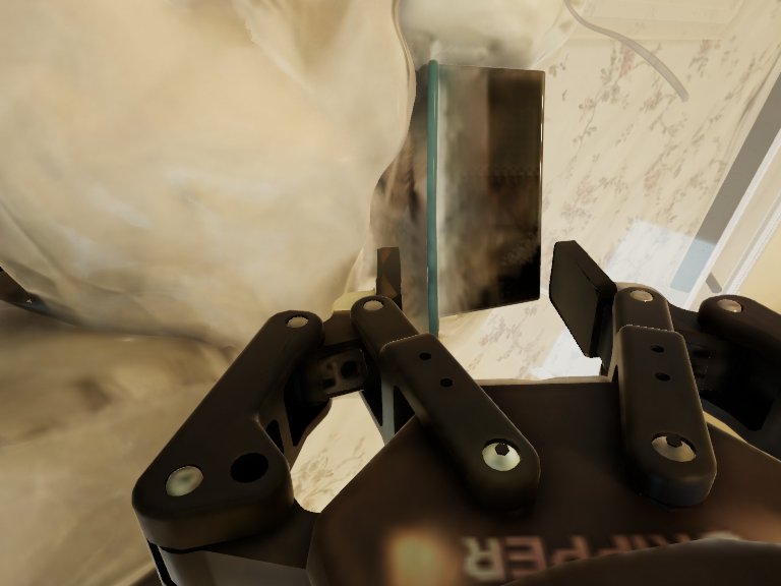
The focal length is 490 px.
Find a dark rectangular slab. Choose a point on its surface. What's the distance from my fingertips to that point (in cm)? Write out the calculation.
Where the fingertips would meet: at (472, 265), depth ~ 17.0 cm
Dark rectangular slab: at (505, 210), depth ~ 16.7 cm
Ahead = object depth - fingertip depth = 16.7 - 17.0 = -0.3 cm
Right of the fingertips ~ 1.1 cm
Down from the fingertips ~ -1.9 cm
Total distance = sqrt(ahead**2 + right**2 + down**2) = sqrt((-0.3)**2 + 1.1**2 + (-1.9)**2) = 2.2 cm
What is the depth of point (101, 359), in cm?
17.5
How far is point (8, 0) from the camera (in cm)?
15.9
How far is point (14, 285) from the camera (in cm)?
20.9
